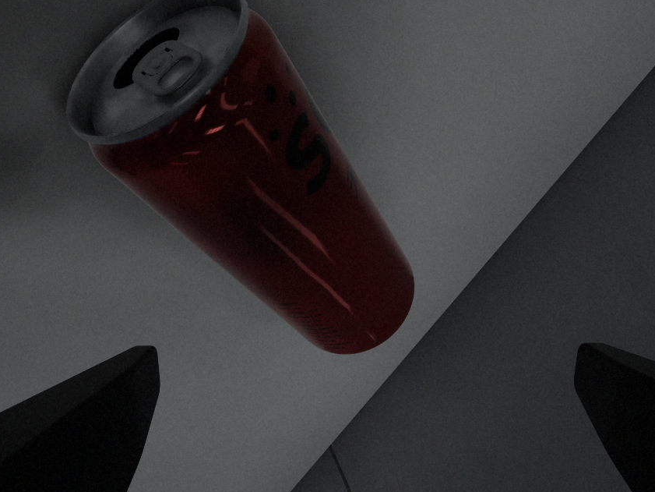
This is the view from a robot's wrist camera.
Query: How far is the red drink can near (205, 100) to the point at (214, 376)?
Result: ~20.8 cm.
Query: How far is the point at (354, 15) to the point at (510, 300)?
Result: ~20.8 cm.
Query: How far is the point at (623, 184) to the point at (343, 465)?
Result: ~28.6 cm.
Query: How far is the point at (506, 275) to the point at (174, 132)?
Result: ~25.7 cm.
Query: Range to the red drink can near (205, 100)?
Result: ~11.3 cm.
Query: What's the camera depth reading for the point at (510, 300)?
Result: ~32.1 cm.
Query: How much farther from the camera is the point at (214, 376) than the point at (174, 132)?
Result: ~17.5 cm.
